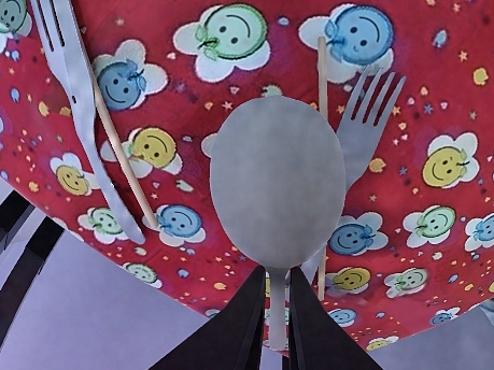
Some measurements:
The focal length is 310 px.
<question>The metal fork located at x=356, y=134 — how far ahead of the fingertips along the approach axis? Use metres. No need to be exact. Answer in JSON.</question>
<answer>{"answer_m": 0.07}</answer>
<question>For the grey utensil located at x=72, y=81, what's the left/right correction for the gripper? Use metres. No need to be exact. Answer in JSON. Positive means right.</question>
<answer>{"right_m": -0.10}</answer>
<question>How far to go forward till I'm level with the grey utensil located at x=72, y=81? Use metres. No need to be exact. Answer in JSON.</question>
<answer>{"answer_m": 0.05}</answer>
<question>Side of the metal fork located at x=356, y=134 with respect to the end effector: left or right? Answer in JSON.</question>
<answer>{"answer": "right"}</answer>
